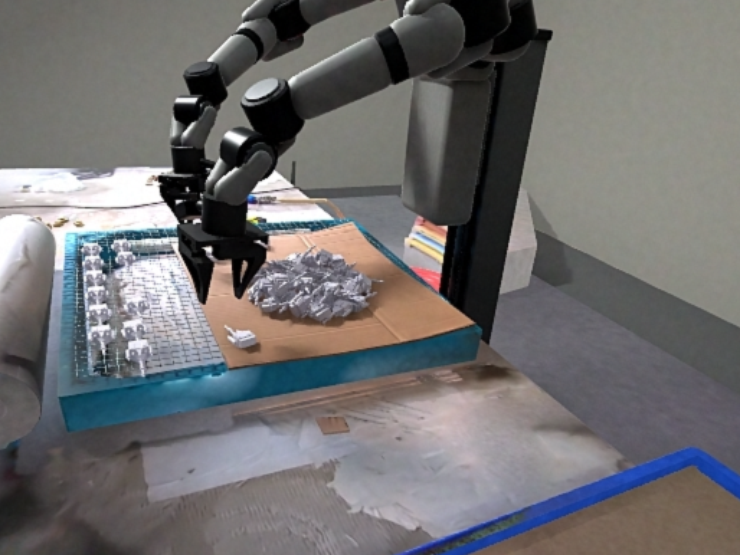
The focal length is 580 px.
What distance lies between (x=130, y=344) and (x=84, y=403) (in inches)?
3.86

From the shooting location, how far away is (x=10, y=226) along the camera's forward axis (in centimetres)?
104.3

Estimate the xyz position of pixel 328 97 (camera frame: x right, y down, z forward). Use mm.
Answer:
(-50, -216, 719)

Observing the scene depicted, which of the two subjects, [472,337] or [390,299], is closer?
[472,337]

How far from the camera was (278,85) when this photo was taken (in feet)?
2.337

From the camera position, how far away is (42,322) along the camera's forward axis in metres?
0.802

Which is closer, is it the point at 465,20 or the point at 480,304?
the point at 465,20

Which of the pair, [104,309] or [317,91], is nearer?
[317,91]

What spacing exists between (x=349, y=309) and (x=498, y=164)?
0.531 metres

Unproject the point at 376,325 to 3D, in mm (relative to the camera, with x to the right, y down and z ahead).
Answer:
(10, 76, 888)

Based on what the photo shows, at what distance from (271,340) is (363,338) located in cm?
13.5

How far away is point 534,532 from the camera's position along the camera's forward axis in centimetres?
51.6

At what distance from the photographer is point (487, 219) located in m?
1.279

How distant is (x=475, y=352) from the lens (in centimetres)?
92.7

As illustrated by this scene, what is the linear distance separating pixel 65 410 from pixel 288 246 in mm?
583

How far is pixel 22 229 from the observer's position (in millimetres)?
1038

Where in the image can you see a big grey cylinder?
(13, 291)

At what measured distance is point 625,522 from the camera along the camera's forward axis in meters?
0.536
